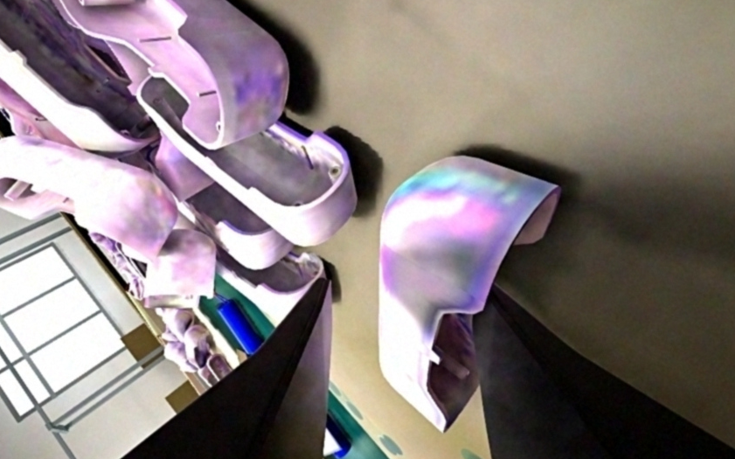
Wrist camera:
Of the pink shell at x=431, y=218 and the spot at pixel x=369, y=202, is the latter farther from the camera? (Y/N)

Y

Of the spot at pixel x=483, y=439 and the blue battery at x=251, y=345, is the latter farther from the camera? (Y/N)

Y

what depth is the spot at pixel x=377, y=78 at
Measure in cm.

9.7 cm

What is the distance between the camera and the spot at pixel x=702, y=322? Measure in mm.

73 mm

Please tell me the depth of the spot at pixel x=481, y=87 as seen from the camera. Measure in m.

0.079 m

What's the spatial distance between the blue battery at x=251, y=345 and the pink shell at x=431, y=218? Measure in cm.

38.4 cm

